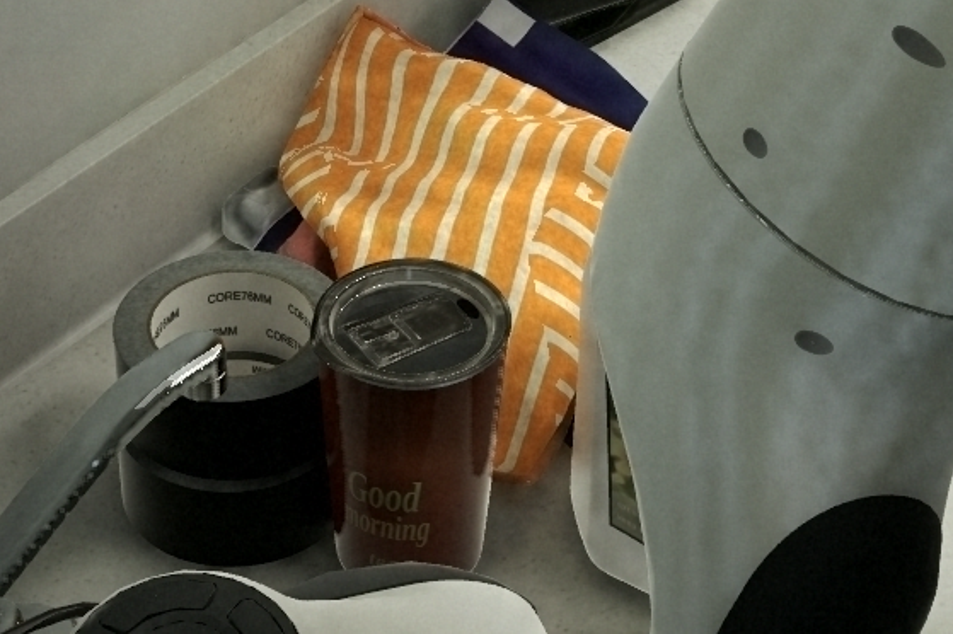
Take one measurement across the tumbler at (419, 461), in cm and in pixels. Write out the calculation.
Real size ≈ 7.7 cm
Opposite edges: (327, 469), (494, 456)
Size in pixels = sqrt((494 - 327)^2 + (469 - 456)^2) = 168 px
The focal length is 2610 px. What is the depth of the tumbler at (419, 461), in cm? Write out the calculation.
Distance from the camera = focal length * real size / size in pixels = 2610 * 7.7 / 168 = 119.6 cm
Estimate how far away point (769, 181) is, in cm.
62.0
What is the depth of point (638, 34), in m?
1.64
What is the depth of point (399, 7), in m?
1.53
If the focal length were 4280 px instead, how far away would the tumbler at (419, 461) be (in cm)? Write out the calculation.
Distance from the camera = focal length * real size / size in pixels = 4280 * 7.7 / 168 = 196.2 cm
